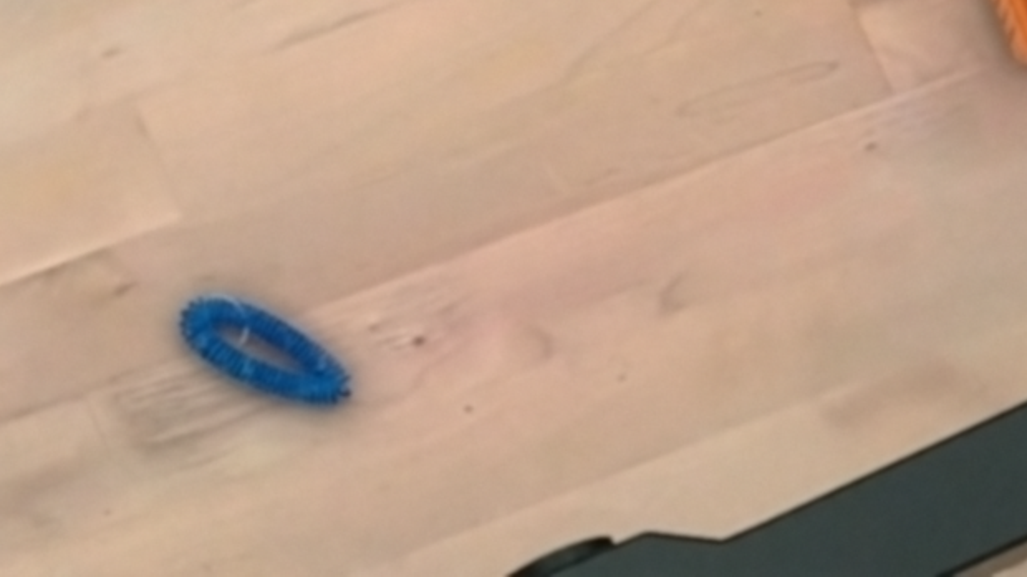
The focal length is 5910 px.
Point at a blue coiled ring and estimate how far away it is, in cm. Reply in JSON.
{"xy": [202, 332], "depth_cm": 207.5}
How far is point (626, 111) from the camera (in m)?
2.140
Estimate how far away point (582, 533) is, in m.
2.078
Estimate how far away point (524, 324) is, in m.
2.104
